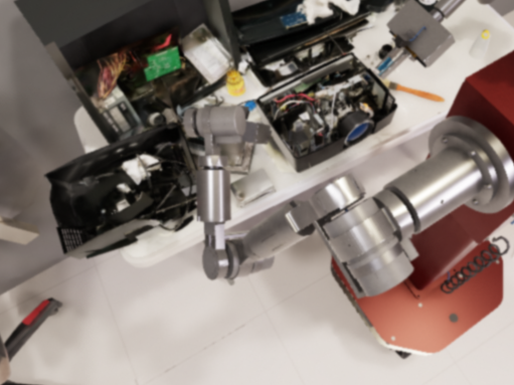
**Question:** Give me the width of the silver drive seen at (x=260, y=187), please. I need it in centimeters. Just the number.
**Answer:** 10.1

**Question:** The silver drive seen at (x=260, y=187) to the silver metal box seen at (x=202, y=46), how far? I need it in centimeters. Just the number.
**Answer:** 47.0

